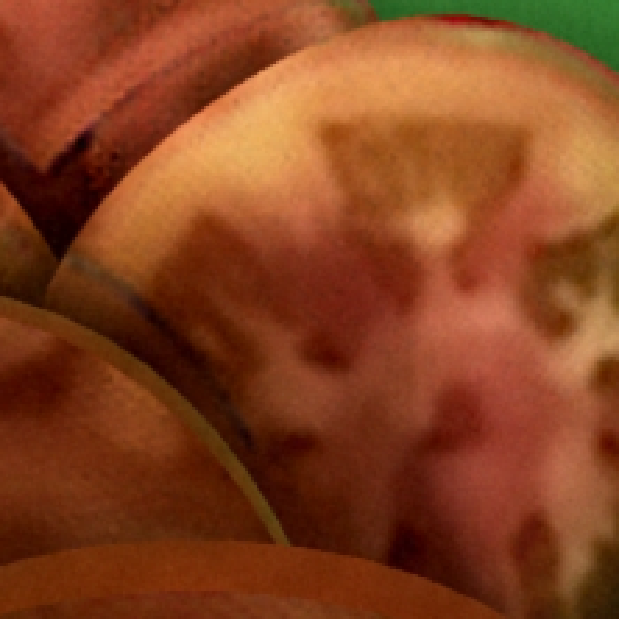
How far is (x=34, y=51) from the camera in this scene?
0.445 ft

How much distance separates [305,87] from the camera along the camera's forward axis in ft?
0.413

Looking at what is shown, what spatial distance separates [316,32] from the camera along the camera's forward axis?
0.456 feet

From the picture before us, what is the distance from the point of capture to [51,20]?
136 mm

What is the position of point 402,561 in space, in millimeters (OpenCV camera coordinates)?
(9, 24, 131)

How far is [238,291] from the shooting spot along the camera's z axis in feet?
0.411

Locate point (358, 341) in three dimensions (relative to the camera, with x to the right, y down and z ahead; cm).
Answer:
(0.5, 0.3, 12.9)

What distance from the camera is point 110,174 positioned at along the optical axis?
0.447 feet

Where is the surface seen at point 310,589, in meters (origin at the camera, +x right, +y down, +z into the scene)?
(0.000, 0.017, 0.084)

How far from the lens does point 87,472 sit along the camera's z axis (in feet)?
0.366

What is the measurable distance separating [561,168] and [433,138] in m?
0.013

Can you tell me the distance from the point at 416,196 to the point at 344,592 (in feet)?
0.176

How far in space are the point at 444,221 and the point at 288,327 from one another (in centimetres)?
1.8

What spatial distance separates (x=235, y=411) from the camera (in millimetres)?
126

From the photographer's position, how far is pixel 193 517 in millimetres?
113
